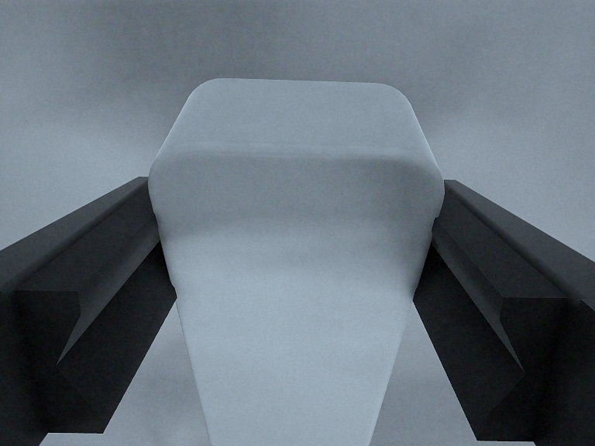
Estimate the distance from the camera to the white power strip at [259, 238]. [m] 0.083
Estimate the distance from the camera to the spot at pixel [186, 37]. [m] 0.150
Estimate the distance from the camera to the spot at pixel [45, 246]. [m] 0.063
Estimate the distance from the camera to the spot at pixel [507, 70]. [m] 0.132
